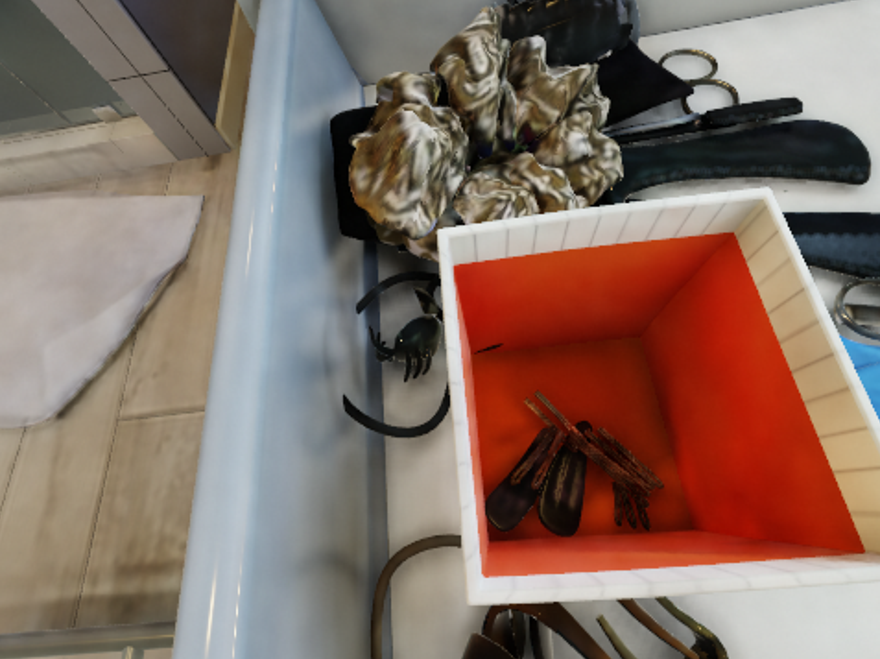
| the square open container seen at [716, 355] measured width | 7 cm. |
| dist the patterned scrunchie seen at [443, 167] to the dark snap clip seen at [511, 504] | 12 cm. |
